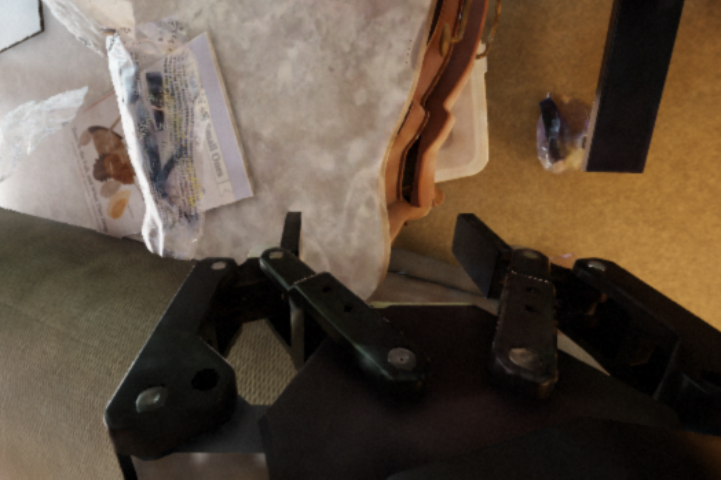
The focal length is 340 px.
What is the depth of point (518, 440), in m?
0.038
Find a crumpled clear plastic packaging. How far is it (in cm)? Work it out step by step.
Pixel: (175, 153)
Opposite edges: (144, 22), (192, 258)
Size in the image = √((192 − 144)² + (258 − 22)²) = 241 px
True size ≈ 21.5 cm
Distance = focal length × true size / size in the image = 340 × 21.5 / 241 = 30.3 cm
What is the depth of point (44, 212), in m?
0.451
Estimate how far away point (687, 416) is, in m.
0.073
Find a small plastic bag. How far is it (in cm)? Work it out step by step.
Pixel: (553, 143)
Opposite edges: (554, 173), (567, 96)
Size in the image = √((567 − 554)² + (173 − 96)²) = 78 px
True size ≈ 14.1 cm
Distance = focal length × true size / size in the image = 340 × 14.1 / 78 = 61.5 cm
